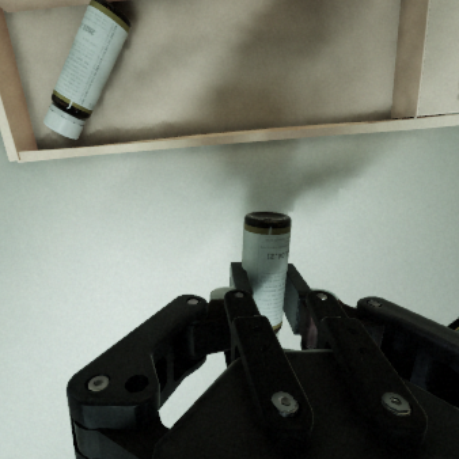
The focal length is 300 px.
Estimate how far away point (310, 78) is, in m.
0.20
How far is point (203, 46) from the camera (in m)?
0.19
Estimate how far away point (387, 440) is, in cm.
6.4
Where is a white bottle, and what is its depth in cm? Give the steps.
Position in the image: (82, 82)
Endpoints: (63, 118), (114, 6)
Span in the image = sqrt((114 - 63)^2 + (118 - 6)^2) = 123 px
Real span ≈ 6.7 cm
Distance = focal length * real span / span in the image = 300 * 6.7 / 123 = 16.3 cm
